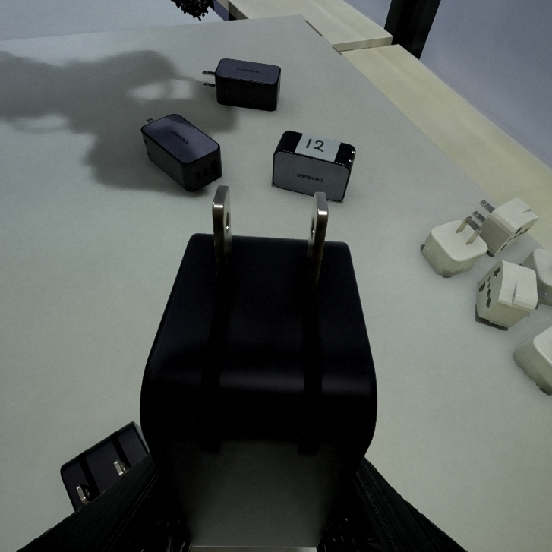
Query: The white travel adapter seen at 512,221 — how much sideways and how much up or down to line up, in cm? Just the number. Count left and up as positive.
Result: (-18.5, +1.2)
Query: how far to the black charger seen at 262,94 from the fingertips
(in cm) Just the number.
Result: 37.4
Query: What forward advance puts the fingertips level with the white travel adapter seen at 512,221, in cm? Just the number.
Result: 20.2
